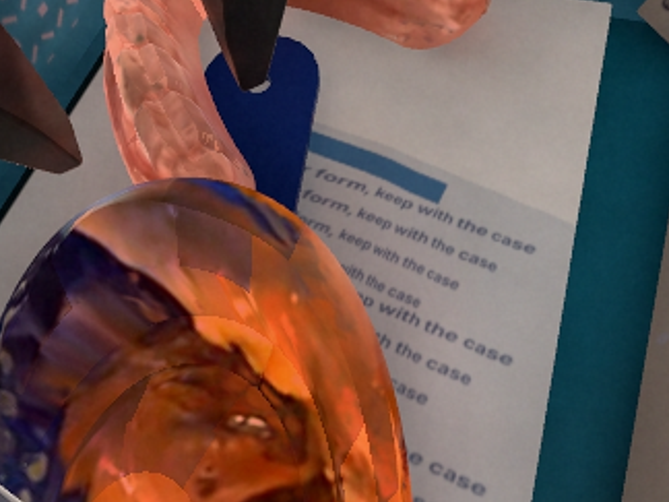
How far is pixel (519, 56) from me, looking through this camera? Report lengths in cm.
Roughly 10.7 centimetres

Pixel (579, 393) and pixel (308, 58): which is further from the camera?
Pixel (308, 58)

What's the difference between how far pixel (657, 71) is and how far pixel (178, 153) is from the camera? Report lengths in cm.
Roughly 2.4 centimetres

